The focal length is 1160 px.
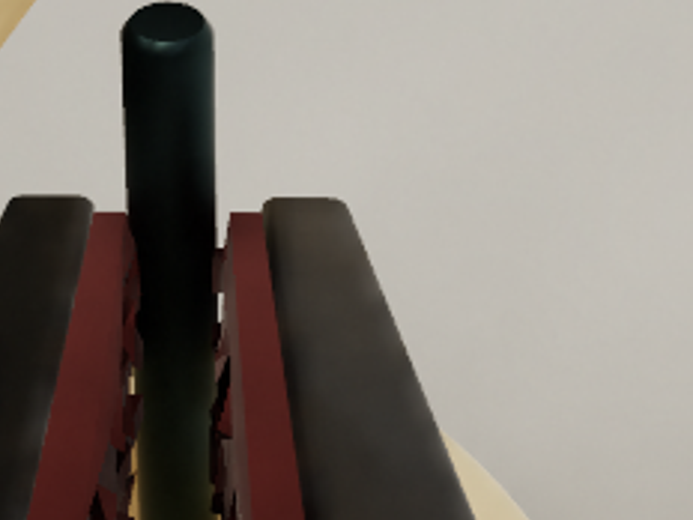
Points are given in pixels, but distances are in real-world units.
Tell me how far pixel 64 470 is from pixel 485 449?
0.164 meters

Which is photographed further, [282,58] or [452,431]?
[282,58]

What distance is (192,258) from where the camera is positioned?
0.228 ft

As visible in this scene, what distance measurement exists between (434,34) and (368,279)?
0.194 meters

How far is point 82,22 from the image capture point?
0.941 feet

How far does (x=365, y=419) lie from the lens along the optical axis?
49 mm

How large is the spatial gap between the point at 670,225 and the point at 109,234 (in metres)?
0.162

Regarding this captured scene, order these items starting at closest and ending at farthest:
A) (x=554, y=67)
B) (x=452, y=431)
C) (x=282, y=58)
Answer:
(x=452, y=431), (x=554, y=67), (x=282, y=58)

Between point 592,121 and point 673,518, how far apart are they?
0.254 feet

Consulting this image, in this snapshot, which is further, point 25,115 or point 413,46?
point 25,115

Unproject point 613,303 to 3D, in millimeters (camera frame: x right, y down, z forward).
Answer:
(46, 8, 209)

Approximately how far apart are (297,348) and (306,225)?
1.5cm

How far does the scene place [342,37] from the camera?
0.257 metres

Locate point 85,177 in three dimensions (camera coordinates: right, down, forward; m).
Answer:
(-0.060, -0.019, 0.262)

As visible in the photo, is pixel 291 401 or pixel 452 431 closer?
pixel 291 401

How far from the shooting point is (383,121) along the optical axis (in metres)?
0.243

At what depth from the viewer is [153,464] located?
0.271ft

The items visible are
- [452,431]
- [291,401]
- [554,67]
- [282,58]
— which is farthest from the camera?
[282,58]

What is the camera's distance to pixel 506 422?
0.204m

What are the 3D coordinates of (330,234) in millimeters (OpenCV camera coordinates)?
(-1, -1, 67)

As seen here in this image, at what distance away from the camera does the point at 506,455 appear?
202 millimetres

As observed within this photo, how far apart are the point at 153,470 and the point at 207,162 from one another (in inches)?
1.10

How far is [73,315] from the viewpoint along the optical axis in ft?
0.187
